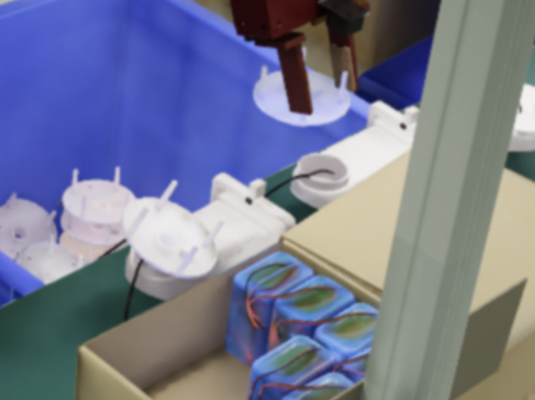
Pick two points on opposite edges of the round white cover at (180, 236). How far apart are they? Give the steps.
Real size ≈ 8.4 cm
Edges: (133, 200), (215, 263)
Size in the image = √((215 − 133)² + (263 − 200)²) = 103 px
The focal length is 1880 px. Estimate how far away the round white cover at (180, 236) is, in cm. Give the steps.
Depth = focal length × real size / size in the image = 1880 × 8.4 / 103 = 153.3 cm
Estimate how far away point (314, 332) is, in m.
1.341
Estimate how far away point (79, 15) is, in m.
2.116
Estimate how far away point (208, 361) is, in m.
1.393
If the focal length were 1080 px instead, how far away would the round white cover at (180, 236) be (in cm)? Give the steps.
Depth = focal length × real size / size in the image = 1080 × 8.4 / 103 = 88.1 cm
